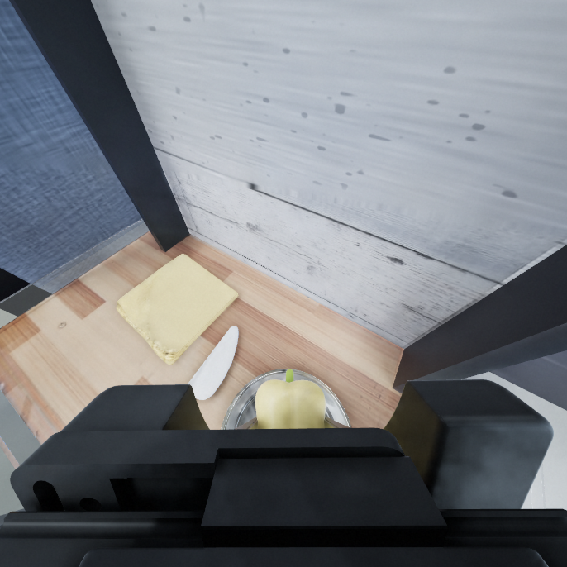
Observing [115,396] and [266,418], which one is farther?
[266,418]

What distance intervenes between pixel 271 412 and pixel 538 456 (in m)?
0.10

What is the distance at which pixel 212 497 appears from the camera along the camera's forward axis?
0.089 feet

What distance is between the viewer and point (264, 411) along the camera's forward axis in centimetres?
12.0

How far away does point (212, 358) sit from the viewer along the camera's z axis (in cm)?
20.8

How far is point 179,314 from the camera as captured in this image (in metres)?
0.24

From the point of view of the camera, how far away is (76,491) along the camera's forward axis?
1.22 inches

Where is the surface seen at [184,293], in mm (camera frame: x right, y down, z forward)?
(-123, 17, 254)

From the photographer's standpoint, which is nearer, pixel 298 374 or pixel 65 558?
pixel 65 558

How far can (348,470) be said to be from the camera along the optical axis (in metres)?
0.03

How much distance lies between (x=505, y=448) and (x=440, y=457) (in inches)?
0.44

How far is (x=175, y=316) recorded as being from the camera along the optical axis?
23.5cm

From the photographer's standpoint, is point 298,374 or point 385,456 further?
point 298,374

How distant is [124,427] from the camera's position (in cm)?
3.6

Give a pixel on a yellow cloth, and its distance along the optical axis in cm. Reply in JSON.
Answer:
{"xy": [186, 310], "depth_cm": 24.0}

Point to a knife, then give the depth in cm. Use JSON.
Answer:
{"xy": [220, 367], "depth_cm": 20.4}

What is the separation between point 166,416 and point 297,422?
99 millimetres

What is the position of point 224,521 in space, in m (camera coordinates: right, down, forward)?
(-0.007, 0.029, 0.025)

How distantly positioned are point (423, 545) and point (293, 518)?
0.052ft
